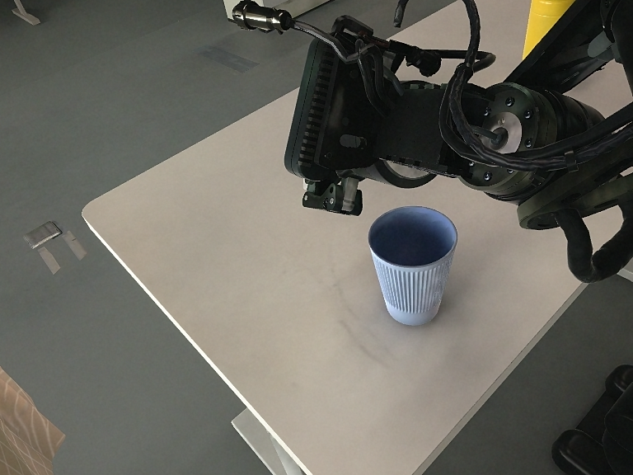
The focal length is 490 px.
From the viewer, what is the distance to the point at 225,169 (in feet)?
2.50

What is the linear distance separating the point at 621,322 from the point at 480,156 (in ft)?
4.50

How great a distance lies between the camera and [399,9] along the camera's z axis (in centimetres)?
27.5

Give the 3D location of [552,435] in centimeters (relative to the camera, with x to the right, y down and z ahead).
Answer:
(54.5, 45.7, 112.5)

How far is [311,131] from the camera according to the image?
0.922ft

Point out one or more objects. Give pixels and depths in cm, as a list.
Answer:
- blue cup (429, 248): 50.4 cm

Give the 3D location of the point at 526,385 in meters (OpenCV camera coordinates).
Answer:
(0.525, 0.370, 1.219)

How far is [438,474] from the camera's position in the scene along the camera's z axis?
109.9 cm

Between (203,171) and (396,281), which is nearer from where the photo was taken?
(396,281)

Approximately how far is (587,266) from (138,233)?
58.0 cm

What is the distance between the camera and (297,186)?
704 mm

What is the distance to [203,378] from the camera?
136.0 centimetres

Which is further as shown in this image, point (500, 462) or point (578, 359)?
point (578, 359)

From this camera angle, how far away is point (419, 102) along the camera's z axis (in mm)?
262

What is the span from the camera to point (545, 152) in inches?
6.90

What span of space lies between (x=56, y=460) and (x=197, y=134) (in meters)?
1.52

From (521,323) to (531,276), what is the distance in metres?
0.07

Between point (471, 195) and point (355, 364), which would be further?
point (471, 195)
